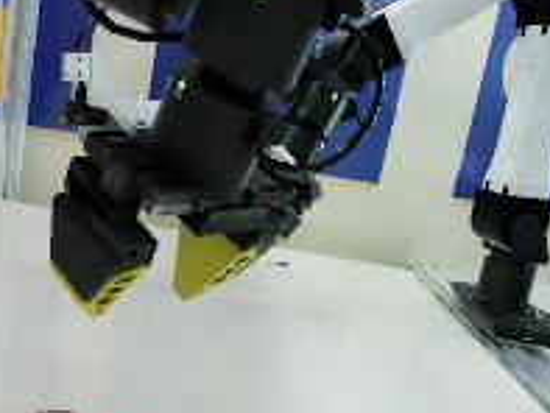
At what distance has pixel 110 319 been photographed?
0.65 metres

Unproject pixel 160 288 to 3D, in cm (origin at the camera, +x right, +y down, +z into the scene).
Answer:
(-13.9, 9.9, 78.4)

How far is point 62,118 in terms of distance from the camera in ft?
1.27

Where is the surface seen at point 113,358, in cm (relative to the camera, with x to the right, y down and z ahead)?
(-13.9, 12.9, 55.3)

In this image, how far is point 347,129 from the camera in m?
1.21

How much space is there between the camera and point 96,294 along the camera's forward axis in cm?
33.3

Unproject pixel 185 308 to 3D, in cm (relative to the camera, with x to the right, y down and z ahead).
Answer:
(-10.1, 11.3, 73.0)

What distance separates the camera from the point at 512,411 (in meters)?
0.63

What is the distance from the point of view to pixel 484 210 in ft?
2.99

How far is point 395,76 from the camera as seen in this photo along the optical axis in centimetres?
120.5

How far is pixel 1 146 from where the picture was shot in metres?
1.15

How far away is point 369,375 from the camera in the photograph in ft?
2.11
